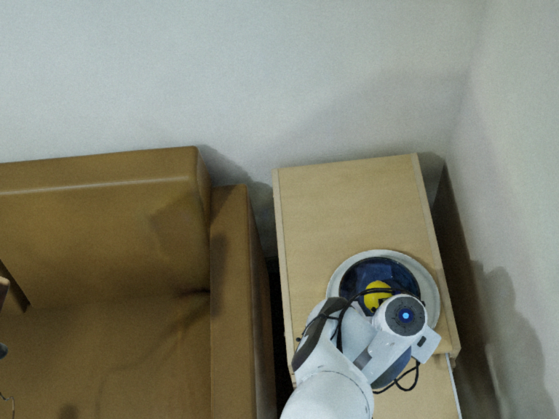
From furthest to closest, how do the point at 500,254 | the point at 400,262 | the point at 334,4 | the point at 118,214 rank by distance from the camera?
the point at 118,214 > the point at 400,262 > the point at 500,254 > the point at 334,4

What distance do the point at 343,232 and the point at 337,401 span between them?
0.82 m

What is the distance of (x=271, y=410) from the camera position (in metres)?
1.83

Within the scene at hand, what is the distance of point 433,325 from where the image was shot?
1.45m

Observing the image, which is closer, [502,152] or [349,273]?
[502,152]

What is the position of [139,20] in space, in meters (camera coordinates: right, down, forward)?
(-0.287, -0.387, 1.304)

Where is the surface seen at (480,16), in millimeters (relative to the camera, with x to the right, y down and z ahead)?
(432, -415, 1365)

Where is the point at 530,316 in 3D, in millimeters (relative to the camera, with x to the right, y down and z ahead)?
(496, 212, 1259)

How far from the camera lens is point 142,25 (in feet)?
4.31

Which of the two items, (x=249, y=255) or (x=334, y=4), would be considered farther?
(x=249, y=255)

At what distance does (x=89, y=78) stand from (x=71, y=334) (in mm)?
784

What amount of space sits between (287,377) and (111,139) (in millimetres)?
1033

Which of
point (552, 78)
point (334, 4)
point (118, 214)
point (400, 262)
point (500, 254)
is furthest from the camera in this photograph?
point (118, 214)

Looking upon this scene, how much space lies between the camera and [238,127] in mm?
1627

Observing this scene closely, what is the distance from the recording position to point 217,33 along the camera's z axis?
135.1cm

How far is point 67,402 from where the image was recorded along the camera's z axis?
1.72 metres

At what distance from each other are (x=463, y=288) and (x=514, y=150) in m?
0.61

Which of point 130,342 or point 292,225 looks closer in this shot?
point 292,225

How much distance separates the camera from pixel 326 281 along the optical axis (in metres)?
1.54

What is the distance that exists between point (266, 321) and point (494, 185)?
861 millimetres

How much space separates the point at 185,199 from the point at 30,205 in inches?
15.66

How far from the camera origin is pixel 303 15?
1326 mm

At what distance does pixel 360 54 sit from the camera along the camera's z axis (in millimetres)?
1437
